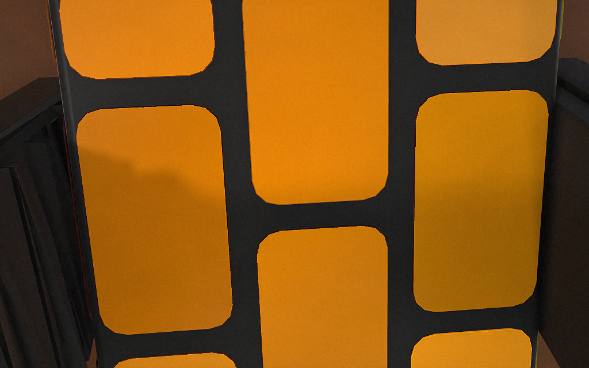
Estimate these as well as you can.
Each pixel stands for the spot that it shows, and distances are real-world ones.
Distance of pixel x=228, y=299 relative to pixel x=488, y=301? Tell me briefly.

That's roughly 3.0 cm.

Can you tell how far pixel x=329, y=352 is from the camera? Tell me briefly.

Approximately 6.5 cm.

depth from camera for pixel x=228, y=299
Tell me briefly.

Pixel x=228, y=299 sits about 6.2 cm away.

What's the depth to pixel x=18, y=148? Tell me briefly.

Approximately 5.4 cm.

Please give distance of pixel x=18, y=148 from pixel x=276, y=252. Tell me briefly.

roughly 2.8 cm

